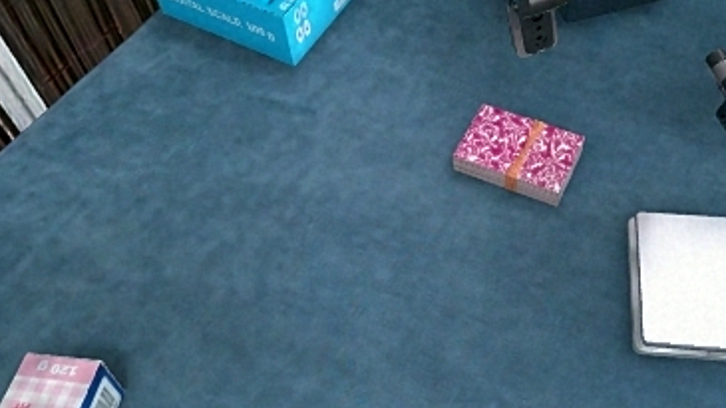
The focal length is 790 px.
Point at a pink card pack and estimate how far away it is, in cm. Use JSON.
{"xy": [502, 158], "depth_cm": 60.9}
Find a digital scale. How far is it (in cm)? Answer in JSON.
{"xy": [705, 263], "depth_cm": 54.5}
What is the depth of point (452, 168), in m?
0.628
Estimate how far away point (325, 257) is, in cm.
58.2
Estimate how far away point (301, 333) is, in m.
0.545
